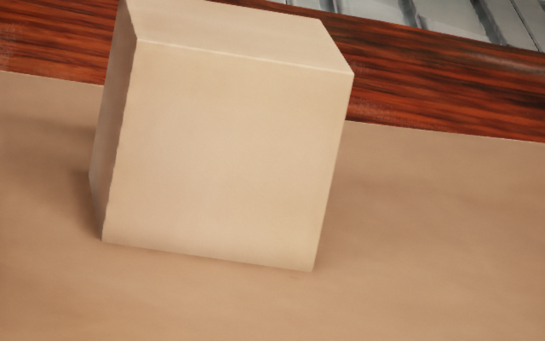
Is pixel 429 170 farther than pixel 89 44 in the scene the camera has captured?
No

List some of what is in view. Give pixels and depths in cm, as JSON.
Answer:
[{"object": "large block", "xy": [240, 158], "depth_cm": 55.4}]

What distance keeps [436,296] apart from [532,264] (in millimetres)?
55

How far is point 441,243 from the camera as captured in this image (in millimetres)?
616

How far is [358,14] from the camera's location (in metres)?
0.94

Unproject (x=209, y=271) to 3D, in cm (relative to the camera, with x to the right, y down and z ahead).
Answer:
(-1.7, 2.7, 55.2)

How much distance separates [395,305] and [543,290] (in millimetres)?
58

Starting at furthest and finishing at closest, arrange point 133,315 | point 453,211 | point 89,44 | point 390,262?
point 89,44 → point 453,211 → point 390,262 → point 133,315

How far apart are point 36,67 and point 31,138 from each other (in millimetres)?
109

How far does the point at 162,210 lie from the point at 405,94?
0.27 m

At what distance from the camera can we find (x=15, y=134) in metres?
0.64

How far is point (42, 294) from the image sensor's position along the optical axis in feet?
1.68

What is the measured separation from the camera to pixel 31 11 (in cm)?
81.8

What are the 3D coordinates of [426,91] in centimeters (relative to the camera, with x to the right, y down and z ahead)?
(6.2, -3.2, 82.3)

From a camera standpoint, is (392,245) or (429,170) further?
(429,170)

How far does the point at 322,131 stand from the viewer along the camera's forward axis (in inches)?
21.85

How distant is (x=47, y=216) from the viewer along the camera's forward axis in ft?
1.86

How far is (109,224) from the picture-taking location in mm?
555
